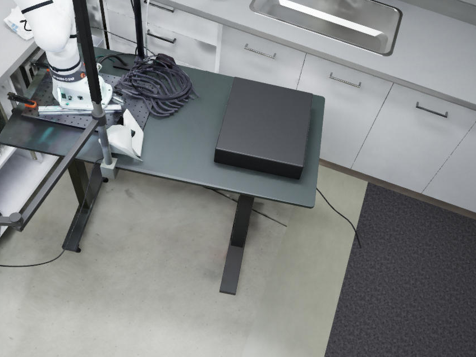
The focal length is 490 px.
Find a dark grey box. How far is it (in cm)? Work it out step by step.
Position in the image: (278, 131)
Opposite edges: (222, 118), (307, 137)
Size in the image = sqrt((307 - 222)^2 + (137 - 118)^2) = 87 px
Physical size: about 33.8 cm
Depth = focal length * physical size / size in the image = 490 * 33.8 / 87 = 190.4 cm
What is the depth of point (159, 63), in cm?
208.5
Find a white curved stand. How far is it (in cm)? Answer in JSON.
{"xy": [124, 144], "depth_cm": 177.1}
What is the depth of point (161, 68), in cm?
210.0
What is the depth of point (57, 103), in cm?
192.4
